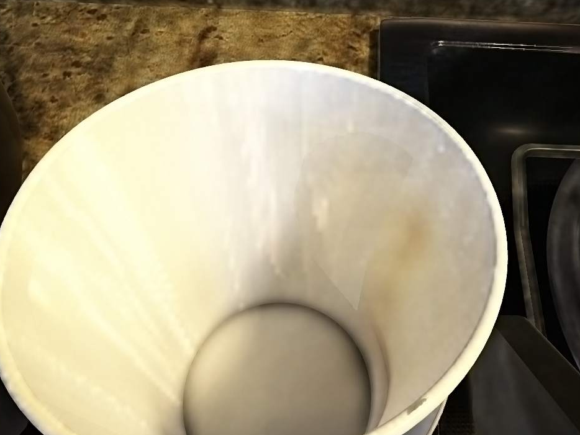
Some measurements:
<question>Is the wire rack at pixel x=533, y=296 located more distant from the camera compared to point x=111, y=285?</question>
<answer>yep</answer>
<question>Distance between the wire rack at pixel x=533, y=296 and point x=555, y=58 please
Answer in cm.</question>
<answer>approximately 17.2 cm</answer>
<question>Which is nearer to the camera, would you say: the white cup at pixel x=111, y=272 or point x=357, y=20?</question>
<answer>the white cup at pixel x=111, y=272</answer>
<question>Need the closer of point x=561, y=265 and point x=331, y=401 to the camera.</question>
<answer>point x=331, y=401</answer>
